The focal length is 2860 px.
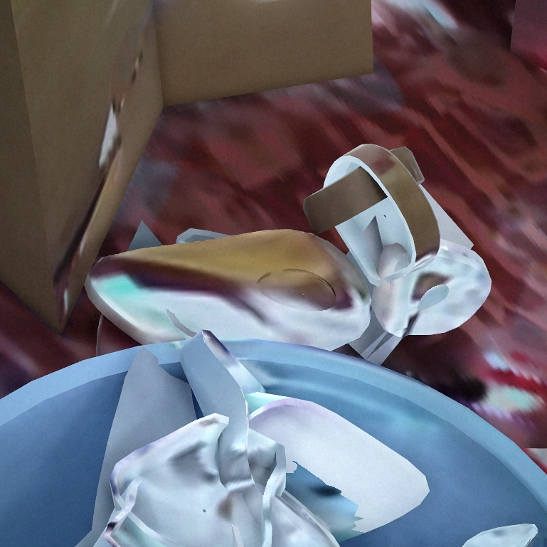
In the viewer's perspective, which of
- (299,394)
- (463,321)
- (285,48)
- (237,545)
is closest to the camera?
(237,545)

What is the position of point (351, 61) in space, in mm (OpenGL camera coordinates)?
(43, 117, -1579)

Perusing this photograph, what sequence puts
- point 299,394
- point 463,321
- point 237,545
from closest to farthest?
point 237,545
point 299,394
point 463,321

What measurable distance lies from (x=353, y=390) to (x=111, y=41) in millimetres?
247

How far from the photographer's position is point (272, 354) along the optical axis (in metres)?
1.33

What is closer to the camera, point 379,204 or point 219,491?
point 219,491

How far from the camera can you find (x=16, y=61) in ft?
4.37

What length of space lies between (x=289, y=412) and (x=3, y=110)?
207mm

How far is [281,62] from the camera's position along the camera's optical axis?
156.5 centimetres

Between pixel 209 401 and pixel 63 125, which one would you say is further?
pixel 63 125

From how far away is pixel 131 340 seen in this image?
1.43 m

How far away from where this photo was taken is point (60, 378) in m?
1.31

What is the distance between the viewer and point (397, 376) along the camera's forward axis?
132.3 centimetres

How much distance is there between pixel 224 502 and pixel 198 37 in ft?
1.18

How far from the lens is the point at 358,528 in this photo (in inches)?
51.34

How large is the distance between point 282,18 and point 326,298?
20.0 cm

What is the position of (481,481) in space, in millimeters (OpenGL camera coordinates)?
(95, -95, -1307)

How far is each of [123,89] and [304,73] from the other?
0.13m

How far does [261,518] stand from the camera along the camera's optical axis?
4.130 feet

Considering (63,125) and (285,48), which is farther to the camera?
(285,48)

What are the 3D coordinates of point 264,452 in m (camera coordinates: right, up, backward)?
(-0.004, -0.079, -1.270)

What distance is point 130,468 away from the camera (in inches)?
49.25

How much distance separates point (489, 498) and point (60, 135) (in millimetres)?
282
